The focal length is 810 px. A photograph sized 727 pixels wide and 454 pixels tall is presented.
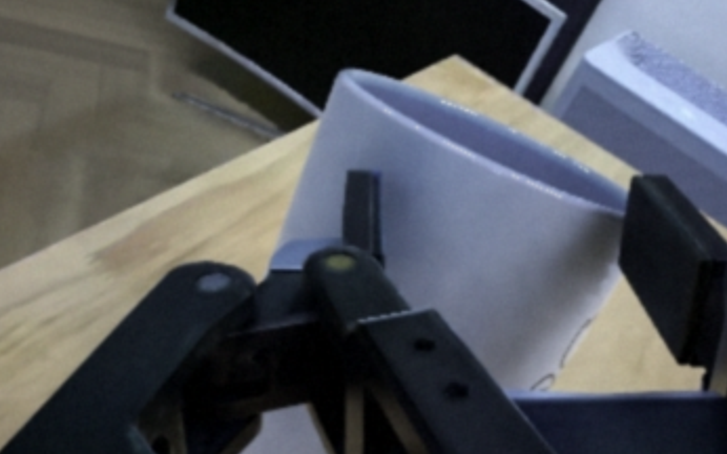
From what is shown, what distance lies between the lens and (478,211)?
0.162m

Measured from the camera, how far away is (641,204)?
15.7 cm

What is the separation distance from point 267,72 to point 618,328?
127.6cm

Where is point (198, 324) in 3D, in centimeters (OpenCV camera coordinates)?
(-2.2, 1.3, 10.6)

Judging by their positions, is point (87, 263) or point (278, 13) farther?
point (278, 13)

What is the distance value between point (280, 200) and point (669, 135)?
90.7 centimetres

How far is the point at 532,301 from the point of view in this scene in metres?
0.171

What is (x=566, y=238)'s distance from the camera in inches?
6.52

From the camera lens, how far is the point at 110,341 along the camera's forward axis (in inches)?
4.05

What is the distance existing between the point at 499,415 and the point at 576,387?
0.910ft

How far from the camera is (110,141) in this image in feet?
4.706

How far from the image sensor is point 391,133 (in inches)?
6.58

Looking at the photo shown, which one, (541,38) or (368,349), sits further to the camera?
(541,38)

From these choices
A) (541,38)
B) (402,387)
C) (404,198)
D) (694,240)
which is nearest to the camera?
(402,387)

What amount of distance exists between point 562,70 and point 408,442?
150.7 cm

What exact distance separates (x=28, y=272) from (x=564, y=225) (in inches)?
7.87

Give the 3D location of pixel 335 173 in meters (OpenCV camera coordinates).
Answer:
(-0.006, -0.012, 0.179)

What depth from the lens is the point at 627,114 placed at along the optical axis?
1159 mm

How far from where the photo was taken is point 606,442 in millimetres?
91

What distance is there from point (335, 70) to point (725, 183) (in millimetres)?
707

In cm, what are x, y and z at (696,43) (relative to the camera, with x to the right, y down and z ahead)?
(56.9, -31.4, 137.0)

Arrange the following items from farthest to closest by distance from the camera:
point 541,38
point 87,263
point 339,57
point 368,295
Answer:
point 339,57
point 541,38
point 87,263
point 368,295

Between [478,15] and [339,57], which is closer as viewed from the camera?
[478,15]
